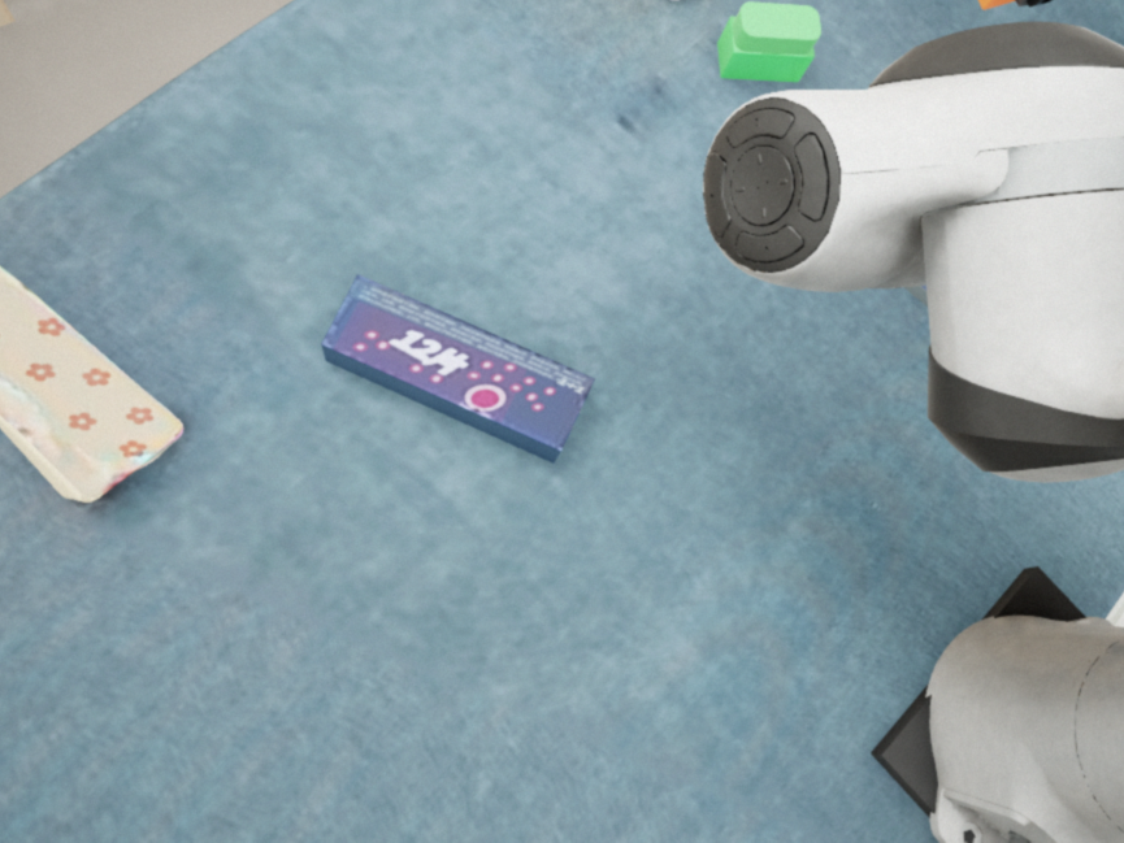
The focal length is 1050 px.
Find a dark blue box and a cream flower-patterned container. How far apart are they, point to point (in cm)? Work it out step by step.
Dark blue box: pixel (506, 391), depth ≈ 65.6 cm
Cream flower-patterned container: pixel (91, 448), depth ≈ 60.1 cm
Gap in the image plane ≈ 23.1 cm
Depth gap = 65.6 − 60.1 = 5.5 cm
Straight-line distance = √(gap in the image plane² + depth gap²) = √(23.1² + 5.5²) = 23.7 cm
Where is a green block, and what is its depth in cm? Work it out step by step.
Position in the image: (779, 46)
Opposite edges: (718, 39), (814, 44)
Size in the image = √((814 − 718)² + (44 − 39)²) = 96 px
Actual size ≈ 7.5 cm
Distance from the camera = focal length × actual size ÷ size in the image = 1050 × 7.5 ÷ 96 = 82.0 cm
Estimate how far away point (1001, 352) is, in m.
0.401
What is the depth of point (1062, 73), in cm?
38.7
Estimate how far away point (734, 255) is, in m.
0.433
